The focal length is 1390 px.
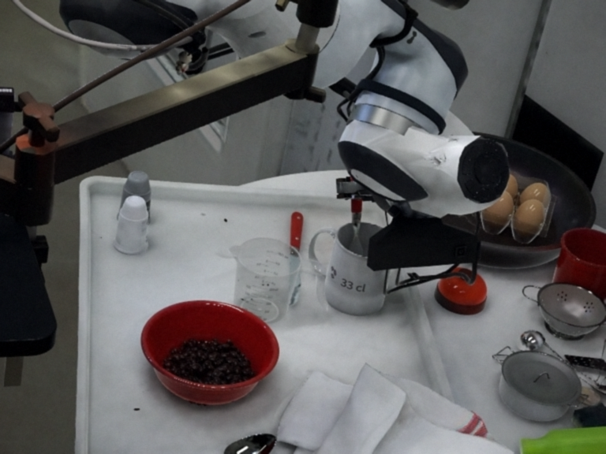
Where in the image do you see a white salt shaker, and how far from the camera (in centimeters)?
(130, 228), 182.0 centimeters

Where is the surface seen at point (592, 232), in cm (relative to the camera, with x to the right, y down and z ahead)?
(40.2, 0.7, 193.7)

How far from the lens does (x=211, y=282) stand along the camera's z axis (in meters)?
1.820

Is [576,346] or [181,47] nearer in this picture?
[181,47]

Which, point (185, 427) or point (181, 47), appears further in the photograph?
point (185, 427)

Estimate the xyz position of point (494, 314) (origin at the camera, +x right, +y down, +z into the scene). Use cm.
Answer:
(25.7, 11.7, 187.5)

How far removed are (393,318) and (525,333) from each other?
0.172 meters

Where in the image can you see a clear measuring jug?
(269,269)

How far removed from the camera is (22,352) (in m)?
1.268

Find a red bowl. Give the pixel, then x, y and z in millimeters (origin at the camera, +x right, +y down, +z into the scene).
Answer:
[155,347], at (-175, 144, 1658)

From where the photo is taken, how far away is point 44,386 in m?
2.678

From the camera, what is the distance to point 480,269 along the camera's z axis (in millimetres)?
1957

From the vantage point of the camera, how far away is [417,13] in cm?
142.1

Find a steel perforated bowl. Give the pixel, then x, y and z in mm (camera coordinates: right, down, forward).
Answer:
[577,297], at (373, 96, 1892)

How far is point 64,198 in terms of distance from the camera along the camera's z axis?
3.207 metres

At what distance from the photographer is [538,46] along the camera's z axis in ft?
7.770

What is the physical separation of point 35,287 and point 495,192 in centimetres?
49.0

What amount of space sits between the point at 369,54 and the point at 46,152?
2.004 m

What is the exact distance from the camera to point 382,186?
1494 millimetres

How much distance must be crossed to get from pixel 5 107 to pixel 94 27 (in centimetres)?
40.1

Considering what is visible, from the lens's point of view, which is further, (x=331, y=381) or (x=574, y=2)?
(x=574, y=2)
